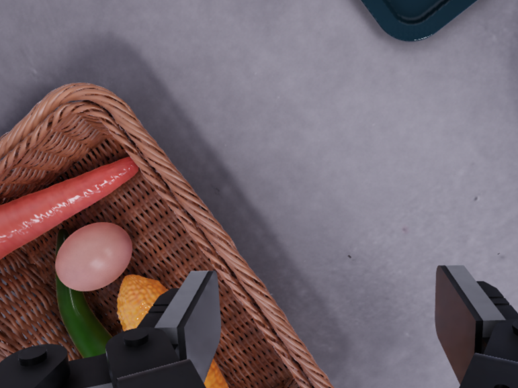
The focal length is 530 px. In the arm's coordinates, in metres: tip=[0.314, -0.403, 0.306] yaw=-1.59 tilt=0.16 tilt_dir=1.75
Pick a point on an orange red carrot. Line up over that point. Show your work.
Orange red carrot: pixel (12, 227)
Spot straight below the gripper: (370, 156)
Error right in the picture ~ -0.232 m
Error up in the picture ~ -0.038 m
Picture right, in the arm's axes = (cos(yaw), sin(yaw)) = (cos(-1.59), sin(-1.59)) = (-0.019, -1.000)
Picture up, in the arm's axes = (-sin(yaw), cos(yaw)) = (1.000, -0.019)
Move = error right * picture right + error up * picture up = -0.232 * (-0.019, -1.000) + (-0.038) * (1.000, -0.019) = (-0.034, 0.233) m
Goal = tip + move = (0.314, -0.403) + (-0.034, 0.233) = (0.280, -0.170) m
Length of the move = sqrt((-0.034)**2 + 0.233**2) = 0.235 m
Lined up before the move (within 0.02 m)? 0.235 >= 0.02, so no
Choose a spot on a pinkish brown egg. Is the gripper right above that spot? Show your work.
Pinkish brown egg: pixel (93, 261)
Spot straight below the gripper: (370, 156)
Error right in the picture ~ -0.180 m
Error up in the picture ~ -0.061 m
Picture right, in the arm's axes = (cos(yaw), sin(yaw)) = (cos(-1.59), sin(-1.59)) = (-0.019, -1.000)
Picture up, in the arm's axes = (-sin(yaw), cos(yaw)) = (1.000, -0.019)
Move = error right * picture right + error up * picture up = -0.180 * (-0.019, -1.000) + (-0.061) * (1.000, -0.019) = (-0.058, 0.181) m
Goal = tip + move = (0.314, -0.403) + (-0.058, 0.181) = (0.256, -0.222) m
Length of the move = sqrt((-0.058)**2 + 0.181**2) = 0.190 m
Lined up (within 0.02 m)? 0.190 >= 0.02, so no
